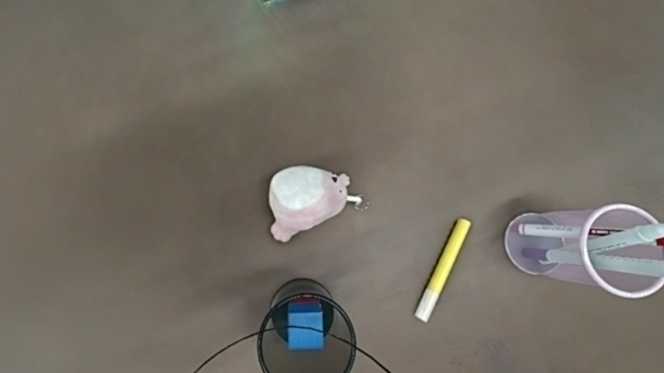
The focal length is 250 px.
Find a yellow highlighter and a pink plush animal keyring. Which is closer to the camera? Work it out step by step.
Yellow highlighter: at (462, 225), depth: about 33.1 cm
Pink plush animal keyring: at (309, 201), depth: about 27.5 cm
Compare the depths: 27.5 < 33.1
Closer: pink plush animal keyring
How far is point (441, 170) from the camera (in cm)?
35.2
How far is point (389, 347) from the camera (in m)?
0.323
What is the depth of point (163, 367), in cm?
31.4
